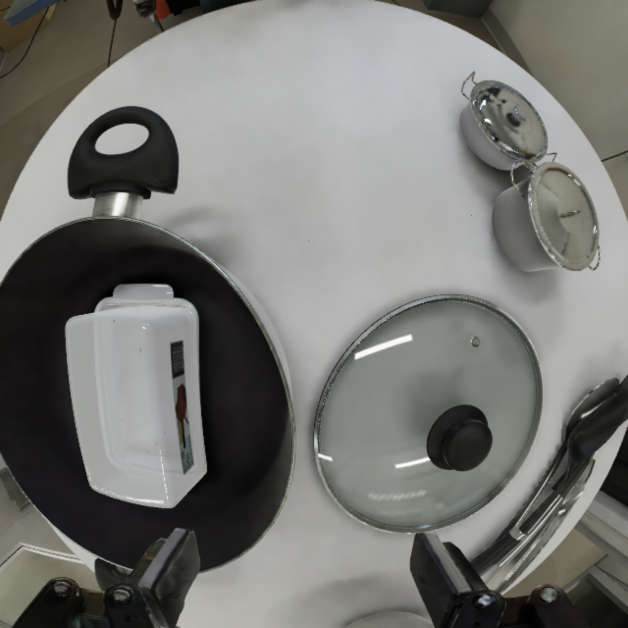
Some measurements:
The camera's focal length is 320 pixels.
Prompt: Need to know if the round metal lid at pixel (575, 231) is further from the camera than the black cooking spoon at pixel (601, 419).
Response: No

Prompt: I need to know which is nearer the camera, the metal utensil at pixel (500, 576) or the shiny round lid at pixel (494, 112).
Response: The shiny round lid is nearer.

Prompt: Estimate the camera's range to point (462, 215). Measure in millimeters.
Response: The camera is 270 millimeters from point (462, 215).

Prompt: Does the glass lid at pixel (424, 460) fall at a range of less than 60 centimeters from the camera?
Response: Yes

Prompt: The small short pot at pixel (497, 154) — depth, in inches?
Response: Somewhere near 10 inches.

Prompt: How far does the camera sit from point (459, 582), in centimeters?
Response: 6 centimeters.

